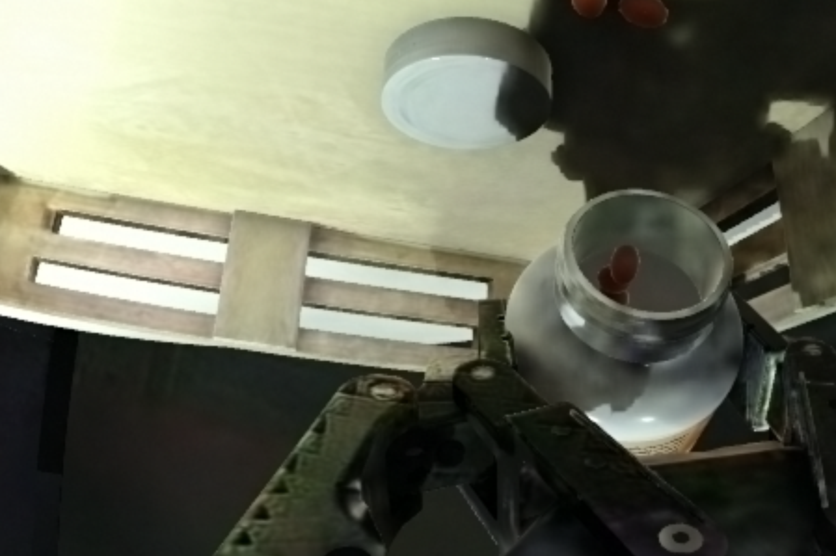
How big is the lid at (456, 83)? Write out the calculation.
Physical size ≈ 3.7 cm
Edges: (381, 83), (551, 83)
Apparent size = 551 − 381 = 170 px
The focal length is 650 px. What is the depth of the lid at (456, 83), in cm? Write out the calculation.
Depth = focal length × physical size ÷ apparent size = 650 × 3.7 ÷ 170 = 14.1 cm
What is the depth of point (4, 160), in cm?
19.6
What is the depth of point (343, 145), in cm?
18.6
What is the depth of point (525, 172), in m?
0.20
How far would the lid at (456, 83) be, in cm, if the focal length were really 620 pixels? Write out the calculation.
Depth = focal length × physical size ÷ apparent size = 620 × 3.7 ÷ 170 = 13.5 cm
